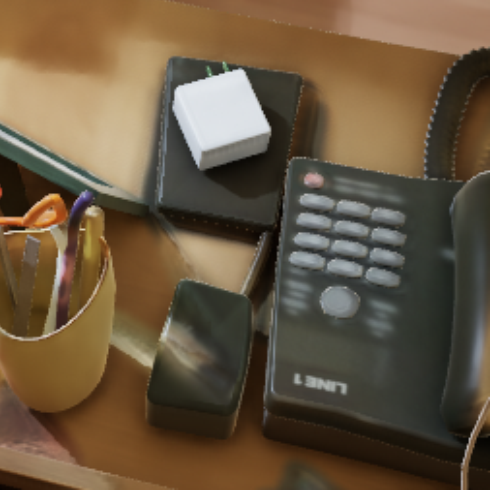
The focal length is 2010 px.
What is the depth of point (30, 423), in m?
1.355
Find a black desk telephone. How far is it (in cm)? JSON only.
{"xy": [351, 330], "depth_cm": 131.5}
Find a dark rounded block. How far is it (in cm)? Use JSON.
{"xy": [206, 382], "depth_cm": 131.2}
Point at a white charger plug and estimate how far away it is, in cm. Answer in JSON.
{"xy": [225, 130], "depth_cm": 140.2}
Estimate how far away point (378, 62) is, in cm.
147.6
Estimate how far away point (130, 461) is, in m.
1.340
